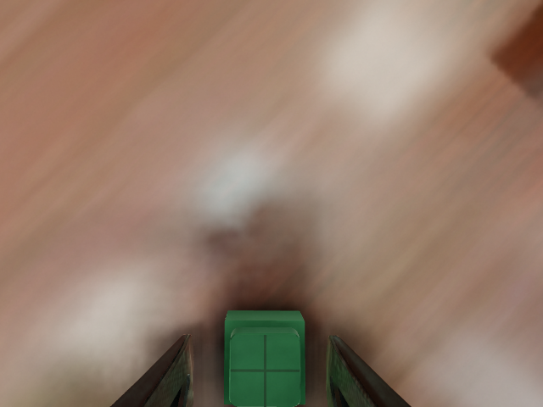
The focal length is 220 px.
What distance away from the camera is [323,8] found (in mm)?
107

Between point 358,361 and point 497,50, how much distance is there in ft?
0.49

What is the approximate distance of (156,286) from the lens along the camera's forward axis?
94 millimetres

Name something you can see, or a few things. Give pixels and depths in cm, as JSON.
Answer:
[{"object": "green toy block", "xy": [270, 380], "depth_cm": 8.2}]

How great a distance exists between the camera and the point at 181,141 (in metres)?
0.10

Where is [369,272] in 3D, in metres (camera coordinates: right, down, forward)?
(0.042, 0.030, 0.101)

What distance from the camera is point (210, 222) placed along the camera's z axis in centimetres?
9.7

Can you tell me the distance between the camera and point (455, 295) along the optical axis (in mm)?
104

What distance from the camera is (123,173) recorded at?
0.10 metres

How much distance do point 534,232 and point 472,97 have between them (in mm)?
66

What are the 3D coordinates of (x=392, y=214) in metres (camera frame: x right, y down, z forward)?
(0.053, 0.005, 0.104)

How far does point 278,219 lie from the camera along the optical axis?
0.327 feet

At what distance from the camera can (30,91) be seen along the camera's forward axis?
94 mm

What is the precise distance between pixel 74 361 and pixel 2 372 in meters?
0.03
